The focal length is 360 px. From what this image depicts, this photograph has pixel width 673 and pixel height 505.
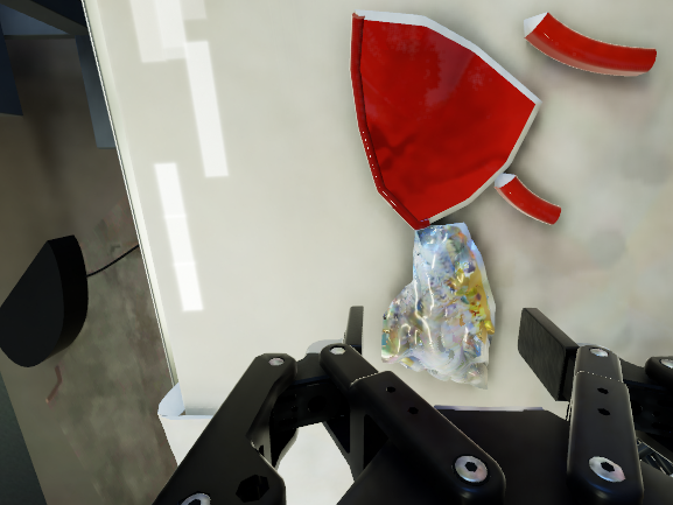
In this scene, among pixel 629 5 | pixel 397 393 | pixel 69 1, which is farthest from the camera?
pixel 69 1

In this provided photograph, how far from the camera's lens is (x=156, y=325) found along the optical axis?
1.212 m

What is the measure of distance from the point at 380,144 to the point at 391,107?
0.62 inches

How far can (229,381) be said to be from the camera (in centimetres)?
20.8

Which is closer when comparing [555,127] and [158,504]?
[158,504]

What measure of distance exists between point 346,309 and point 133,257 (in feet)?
3.776

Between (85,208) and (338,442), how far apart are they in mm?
1281

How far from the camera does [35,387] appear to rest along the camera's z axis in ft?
4.342

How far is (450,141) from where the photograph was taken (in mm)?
158

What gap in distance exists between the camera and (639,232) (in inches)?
6.33

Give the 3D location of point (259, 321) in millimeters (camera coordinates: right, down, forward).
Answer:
(-40, 37, 197)

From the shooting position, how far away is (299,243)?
184mm

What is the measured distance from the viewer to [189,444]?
21.0 centimetres

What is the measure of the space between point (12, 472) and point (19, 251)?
86.0 cm

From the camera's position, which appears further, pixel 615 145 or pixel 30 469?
pixel 30 469

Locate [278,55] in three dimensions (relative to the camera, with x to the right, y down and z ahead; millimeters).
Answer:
(-25, -88, 165)

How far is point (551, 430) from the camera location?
0.262ft
